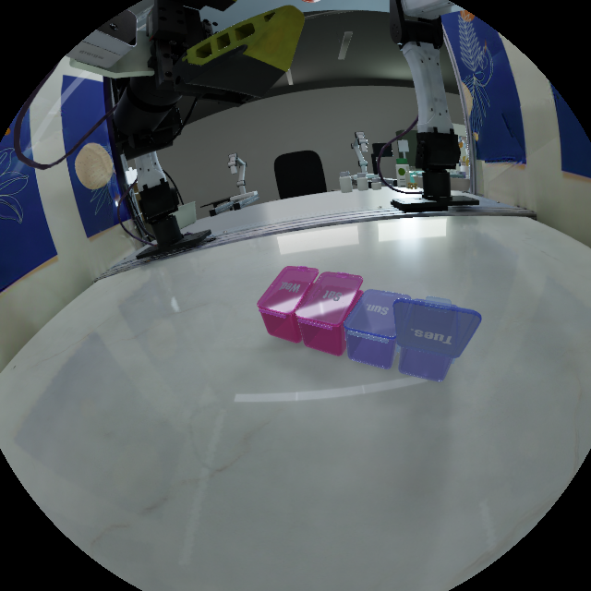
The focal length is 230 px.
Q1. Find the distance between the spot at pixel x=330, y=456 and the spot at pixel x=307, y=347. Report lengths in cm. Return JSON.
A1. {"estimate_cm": 7.0}

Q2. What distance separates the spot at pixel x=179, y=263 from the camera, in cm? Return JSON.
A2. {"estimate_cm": 37.1}

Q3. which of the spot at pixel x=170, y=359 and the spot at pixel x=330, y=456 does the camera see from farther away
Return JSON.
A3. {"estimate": "spot at pixel x=170, y=359"}

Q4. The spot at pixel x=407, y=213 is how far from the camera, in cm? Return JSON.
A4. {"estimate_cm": 38.3}

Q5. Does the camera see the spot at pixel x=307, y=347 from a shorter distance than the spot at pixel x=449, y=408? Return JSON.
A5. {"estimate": false}

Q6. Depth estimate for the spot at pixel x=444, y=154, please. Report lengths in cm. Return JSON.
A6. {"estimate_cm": 30.8}

